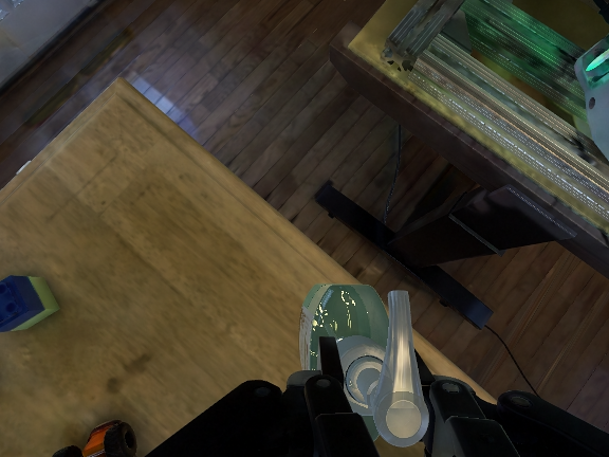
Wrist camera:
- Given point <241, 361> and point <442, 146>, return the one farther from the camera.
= point <442, 146>
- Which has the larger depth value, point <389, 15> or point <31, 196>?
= point <389, 15>
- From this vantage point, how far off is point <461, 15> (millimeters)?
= 392
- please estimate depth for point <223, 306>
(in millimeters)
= 328
